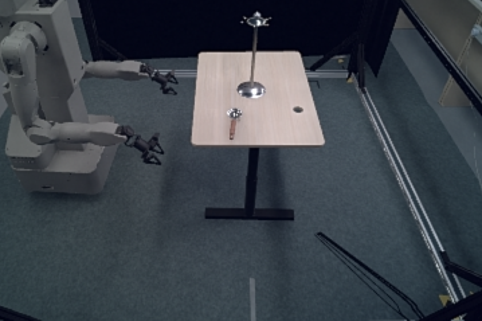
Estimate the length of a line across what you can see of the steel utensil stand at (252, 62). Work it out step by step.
Actual size ≈ 44.1 cm
Edge pixels: (250, 98), (255, 12)
Apparent size = √((255 - 250)² + (98 - 12)²) = 86 px
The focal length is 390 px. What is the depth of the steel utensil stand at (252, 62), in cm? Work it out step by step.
Distance from the camera = focal length × actual size / apparent size = 390 × 44.1 / 86 = 200.0 cm
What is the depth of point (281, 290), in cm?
187.7
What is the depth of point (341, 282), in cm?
189.6
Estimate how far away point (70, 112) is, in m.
2.083
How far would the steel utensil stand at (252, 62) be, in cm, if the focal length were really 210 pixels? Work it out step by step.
Distance from the camera = focal length × actual size / apparent size = 210 × 44.1 / 86 = 107.7 cm
